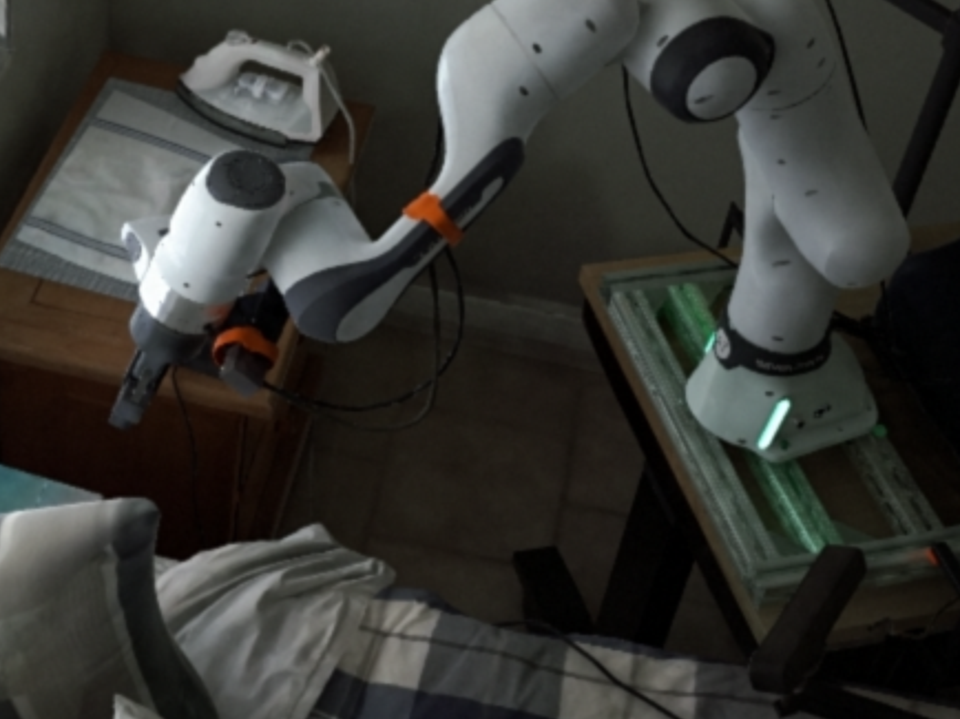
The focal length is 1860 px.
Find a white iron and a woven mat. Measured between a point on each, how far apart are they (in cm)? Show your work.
White iron: pixel (273, 122), depth ≈ 267.0 cm
Woven mat: pixel (100, 282), depth ≈ 245.5 cm
Offset across the image ≈ 32.2 cm
Depth offset = 267.0 - 245.5 = 21.5 cm
Total distance = √(offset across the image² + depth offset²) = √(32.2² + 21.5²) = 38.7 cm
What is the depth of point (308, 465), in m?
3.097
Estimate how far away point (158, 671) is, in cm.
173.9
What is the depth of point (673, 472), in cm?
220.9
